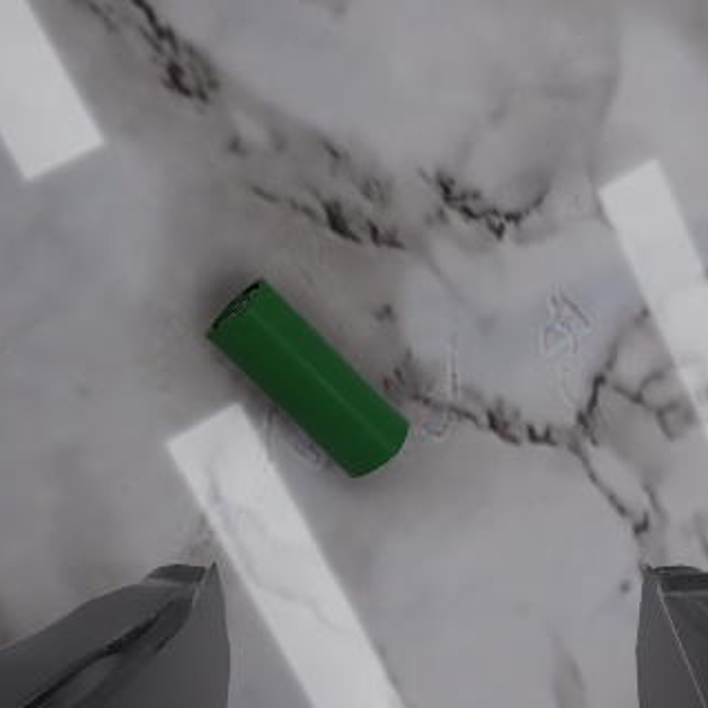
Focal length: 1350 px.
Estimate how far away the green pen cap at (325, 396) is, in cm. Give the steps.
True size ≈ 3.2 cm
Endpoints: (230, 304), (391, 460)
Size in pixels = √((391 - 230)² + (460 - 304)²) = 224 px
Depth = focal length × true size / size in pixels = 1350 × 3.2 / 224 = 19.3 cm
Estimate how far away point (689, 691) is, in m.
0.092
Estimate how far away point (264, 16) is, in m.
0.197
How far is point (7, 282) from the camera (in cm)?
18.4
